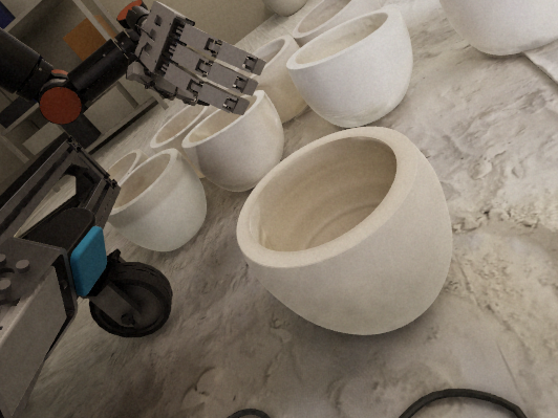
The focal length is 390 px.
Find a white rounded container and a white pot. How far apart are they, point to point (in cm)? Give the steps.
White rounded container: at (366, 211), depth ≈ 52.4 cm
White pot: at (342, 85), depth ≈ 68.9 cm
Offset across the image ≈ 20.6 cm
Depth offset = 68.9 - 52.4 = 16.5 cm
Distance = √(offset across the image² + depth offset²) = √(20.6² + 16.5²) = 26.4 cm
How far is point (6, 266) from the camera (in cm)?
11.8
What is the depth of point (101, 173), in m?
0.670
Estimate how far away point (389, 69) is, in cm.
67.6
